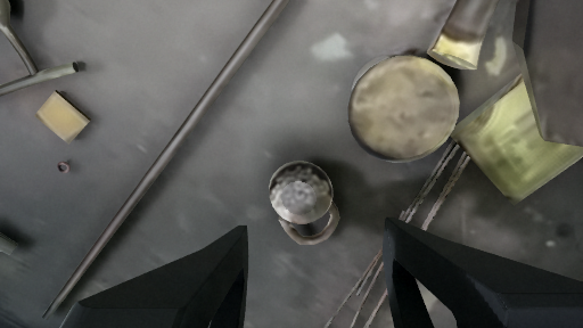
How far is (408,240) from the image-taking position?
0.404 feet

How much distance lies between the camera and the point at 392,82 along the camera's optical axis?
0.139 meters

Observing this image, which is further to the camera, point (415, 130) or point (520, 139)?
point (520, 139)

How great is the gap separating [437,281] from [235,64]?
0.298ft

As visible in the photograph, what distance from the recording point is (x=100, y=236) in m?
0.183

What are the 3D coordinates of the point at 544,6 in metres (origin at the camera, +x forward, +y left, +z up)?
(0.123, -0.063, 0.039)

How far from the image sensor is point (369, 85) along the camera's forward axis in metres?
0.140

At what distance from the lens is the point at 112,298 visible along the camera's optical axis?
0.082 m

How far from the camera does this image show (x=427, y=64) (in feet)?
0.454

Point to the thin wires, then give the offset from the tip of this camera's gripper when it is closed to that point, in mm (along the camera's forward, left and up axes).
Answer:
(444, 190), offset (24, -48, 14)

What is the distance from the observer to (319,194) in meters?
0.166

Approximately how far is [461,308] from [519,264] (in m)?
0.014

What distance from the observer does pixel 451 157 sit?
172 millimetres

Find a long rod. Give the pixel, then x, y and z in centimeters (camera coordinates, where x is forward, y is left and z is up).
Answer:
(182, 132), at (16.5, 3.6, 1.0)

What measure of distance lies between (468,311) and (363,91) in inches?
2.82

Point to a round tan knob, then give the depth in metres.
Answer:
[418,103], 0.142 metres

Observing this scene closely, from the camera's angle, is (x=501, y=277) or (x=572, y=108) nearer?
(x=501, y=277)

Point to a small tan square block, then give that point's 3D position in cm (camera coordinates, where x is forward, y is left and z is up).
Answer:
(73, 122), at (16.6, 7.3, 1.4)

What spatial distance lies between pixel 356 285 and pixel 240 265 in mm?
76

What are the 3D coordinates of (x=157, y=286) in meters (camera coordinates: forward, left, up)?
(0.089, 0.024, -0.022)

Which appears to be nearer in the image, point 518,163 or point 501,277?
point 501,277
